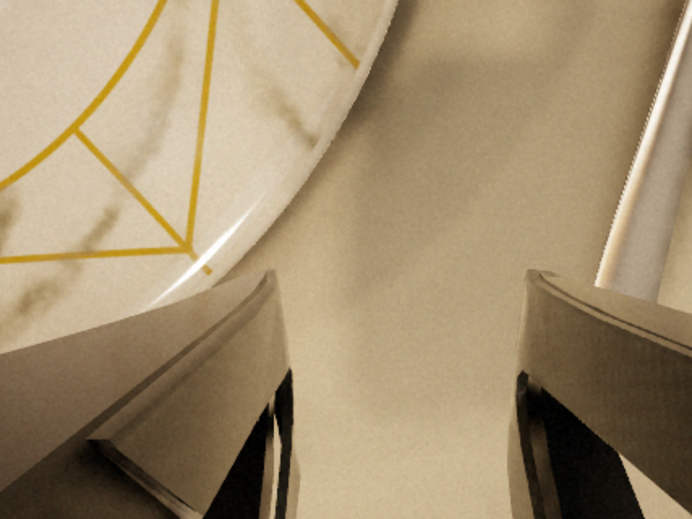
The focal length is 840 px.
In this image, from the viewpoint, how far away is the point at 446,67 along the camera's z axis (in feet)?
0.56

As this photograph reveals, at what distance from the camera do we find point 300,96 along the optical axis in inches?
5.85

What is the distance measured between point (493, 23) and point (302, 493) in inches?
4.34

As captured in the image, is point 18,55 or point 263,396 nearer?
point 263,396

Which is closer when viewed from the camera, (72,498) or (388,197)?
(72,498)

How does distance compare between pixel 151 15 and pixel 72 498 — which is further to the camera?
pixel 151 15

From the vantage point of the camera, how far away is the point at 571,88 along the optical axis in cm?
17.2

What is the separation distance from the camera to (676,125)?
6.70 inches

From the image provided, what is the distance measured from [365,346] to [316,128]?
5.5 cm

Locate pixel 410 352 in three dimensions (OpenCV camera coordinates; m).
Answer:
(0.014, 0.020, 0.184)

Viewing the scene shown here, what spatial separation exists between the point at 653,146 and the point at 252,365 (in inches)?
5.28

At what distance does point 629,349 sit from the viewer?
5.5cm

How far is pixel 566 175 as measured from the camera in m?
0.18

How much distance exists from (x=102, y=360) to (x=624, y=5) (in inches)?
5.98

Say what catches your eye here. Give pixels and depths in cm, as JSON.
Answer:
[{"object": "silver spoon", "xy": [687, 64], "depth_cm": 16.6}]

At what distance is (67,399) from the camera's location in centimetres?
3.7

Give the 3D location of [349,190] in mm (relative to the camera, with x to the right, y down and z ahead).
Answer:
(1, -14, 174)

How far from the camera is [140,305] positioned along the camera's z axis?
0.511 feet
